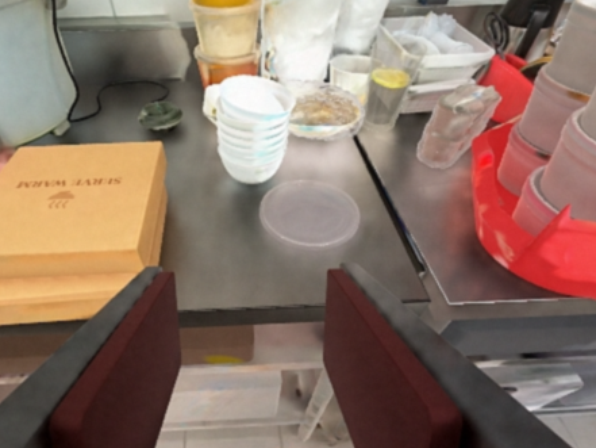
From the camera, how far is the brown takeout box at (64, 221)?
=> About 323 mm.
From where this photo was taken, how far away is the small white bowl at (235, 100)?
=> About 495 mm.
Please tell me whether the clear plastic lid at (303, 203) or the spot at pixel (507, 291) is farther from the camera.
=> The clear plastic lid at (303, 203).
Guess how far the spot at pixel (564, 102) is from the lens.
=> About 469 mm.
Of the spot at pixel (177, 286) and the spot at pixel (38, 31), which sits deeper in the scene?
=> The spot at pixel (38, 31).
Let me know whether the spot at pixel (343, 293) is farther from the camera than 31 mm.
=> Yep.
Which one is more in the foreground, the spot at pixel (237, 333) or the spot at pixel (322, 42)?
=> The spot at pixel (237, 333).
